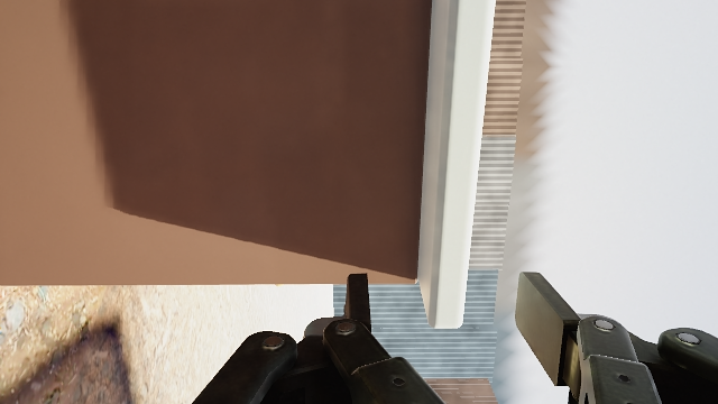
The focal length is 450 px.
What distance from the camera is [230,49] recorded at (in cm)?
18.8

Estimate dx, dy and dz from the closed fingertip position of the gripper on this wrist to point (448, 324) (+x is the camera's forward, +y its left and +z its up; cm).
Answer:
(2.6, -0.8, -1.9)

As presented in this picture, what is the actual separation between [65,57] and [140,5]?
0.041 meters

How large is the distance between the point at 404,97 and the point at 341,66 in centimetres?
3.0

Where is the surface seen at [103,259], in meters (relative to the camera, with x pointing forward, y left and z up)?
(0.225, 0.128, -0.029)

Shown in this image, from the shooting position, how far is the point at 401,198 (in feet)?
0.700

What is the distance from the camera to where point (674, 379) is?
0.110 m

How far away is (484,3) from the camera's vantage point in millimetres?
145

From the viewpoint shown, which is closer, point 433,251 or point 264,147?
point 433,251

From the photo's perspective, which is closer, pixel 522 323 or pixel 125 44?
pixel 522 323

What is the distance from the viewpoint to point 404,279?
23.1 centimetres

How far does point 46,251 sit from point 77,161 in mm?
54

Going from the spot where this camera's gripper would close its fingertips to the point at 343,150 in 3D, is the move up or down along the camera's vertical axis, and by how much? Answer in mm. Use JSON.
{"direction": "up", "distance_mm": 57}

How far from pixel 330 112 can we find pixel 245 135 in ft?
0.130

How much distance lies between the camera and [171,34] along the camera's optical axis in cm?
18.5

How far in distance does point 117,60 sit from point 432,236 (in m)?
0.151

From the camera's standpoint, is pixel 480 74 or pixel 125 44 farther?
pixel 125 44

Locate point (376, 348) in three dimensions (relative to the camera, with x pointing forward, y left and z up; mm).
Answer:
(108, -4, -35)

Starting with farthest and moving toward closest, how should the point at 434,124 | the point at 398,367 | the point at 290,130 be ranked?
the point at 290,130, the point at 434,124, the point at 398,367

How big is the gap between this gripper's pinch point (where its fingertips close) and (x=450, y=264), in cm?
1.8

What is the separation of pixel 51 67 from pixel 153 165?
0.183 feet

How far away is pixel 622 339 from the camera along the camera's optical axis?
11.1 cm

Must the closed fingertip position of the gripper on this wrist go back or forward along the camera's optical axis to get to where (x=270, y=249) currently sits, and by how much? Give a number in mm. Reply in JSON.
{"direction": "forward", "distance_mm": 56}

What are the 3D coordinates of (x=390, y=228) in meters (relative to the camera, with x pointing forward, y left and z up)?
(0.219, -0.016, -0.013)

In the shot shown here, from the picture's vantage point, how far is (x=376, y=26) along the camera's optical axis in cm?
18.4

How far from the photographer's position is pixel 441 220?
0.175 metres

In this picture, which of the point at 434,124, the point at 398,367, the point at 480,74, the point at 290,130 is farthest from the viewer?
the point at 290,130
